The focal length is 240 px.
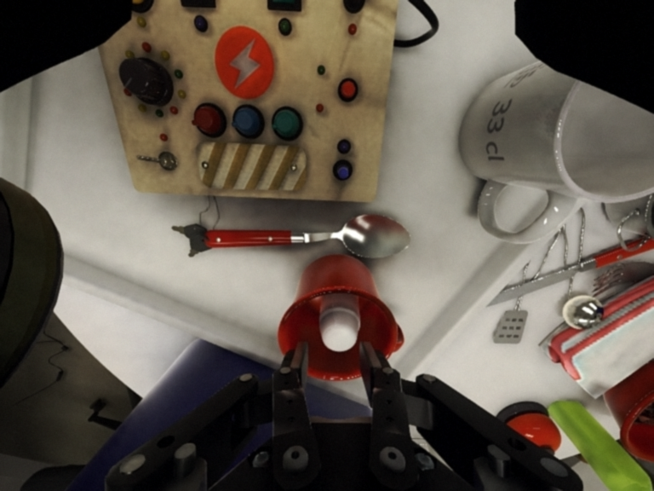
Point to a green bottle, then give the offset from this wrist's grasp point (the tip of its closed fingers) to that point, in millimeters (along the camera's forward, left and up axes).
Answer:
(609, 471), offset (90, -299, -167)

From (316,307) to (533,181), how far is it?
21.1 centimetres

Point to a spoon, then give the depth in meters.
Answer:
(390,233), 0.214 meters

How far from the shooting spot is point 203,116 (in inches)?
6.32

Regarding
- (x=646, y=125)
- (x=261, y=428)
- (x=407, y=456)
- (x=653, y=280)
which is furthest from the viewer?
(x=653, y=280)

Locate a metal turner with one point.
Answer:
(514, 332)

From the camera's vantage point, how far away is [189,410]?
193 millimetres

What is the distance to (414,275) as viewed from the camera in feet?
0.82

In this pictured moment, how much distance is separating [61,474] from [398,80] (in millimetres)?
1725

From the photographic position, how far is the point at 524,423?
305 millimetres

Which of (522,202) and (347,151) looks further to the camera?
(522,202)

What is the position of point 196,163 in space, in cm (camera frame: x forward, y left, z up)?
(18.2, 10.0, 6.3)

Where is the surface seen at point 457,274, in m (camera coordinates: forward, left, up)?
(0.247, -0.137, -0.030)

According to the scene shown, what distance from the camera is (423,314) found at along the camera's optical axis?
0.877ft

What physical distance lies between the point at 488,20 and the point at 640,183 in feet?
0.48

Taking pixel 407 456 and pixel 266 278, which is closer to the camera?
pixel 407 456

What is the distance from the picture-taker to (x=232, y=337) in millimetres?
259

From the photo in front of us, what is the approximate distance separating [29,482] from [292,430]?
1.68 metres

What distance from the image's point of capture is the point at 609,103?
154 millimetres

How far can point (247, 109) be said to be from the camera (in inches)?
6.34

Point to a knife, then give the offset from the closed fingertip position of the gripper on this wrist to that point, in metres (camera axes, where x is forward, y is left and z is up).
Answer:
(592,263), offset (0.073, -0.261, 0.058)
